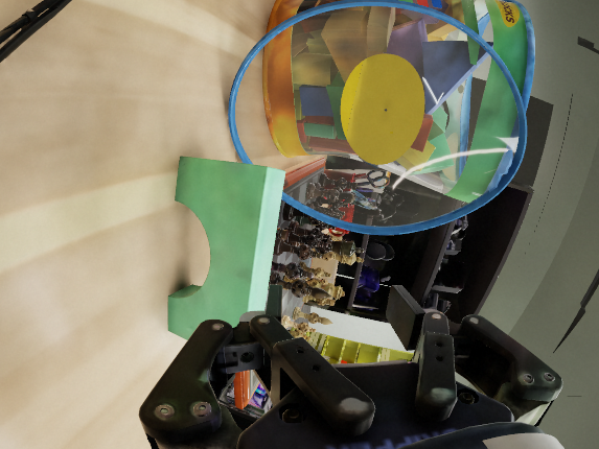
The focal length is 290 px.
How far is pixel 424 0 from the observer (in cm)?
20.0

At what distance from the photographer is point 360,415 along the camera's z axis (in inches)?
2.38

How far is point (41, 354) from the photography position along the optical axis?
0.343ft

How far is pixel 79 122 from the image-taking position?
11.5 centimetres

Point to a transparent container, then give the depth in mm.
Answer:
(382, 114), 244 mm

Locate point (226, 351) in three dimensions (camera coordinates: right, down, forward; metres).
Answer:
(-0.028, 0.049, 0.104)

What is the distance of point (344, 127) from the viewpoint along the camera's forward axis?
0.260 metres

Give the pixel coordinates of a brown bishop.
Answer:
(298, 288)

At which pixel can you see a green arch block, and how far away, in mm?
[236, 289], 201 mm

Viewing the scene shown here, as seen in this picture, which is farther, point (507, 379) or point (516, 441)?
point (507, 379)

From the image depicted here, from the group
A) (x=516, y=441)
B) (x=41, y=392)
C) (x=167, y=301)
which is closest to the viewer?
(x=516, y=441)

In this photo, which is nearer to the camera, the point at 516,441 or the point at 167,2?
the point at 516,441

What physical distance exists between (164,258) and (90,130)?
0.117 m

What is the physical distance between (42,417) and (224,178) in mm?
203

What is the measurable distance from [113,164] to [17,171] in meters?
0.063

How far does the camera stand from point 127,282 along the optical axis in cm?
17.3

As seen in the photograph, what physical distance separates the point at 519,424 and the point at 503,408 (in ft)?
0.142

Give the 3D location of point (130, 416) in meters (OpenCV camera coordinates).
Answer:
(-0.142, 0.161, 0.180)

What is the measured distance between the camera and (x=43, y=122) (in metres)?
0.094

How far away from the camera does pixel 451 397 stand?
6.3 centimetres
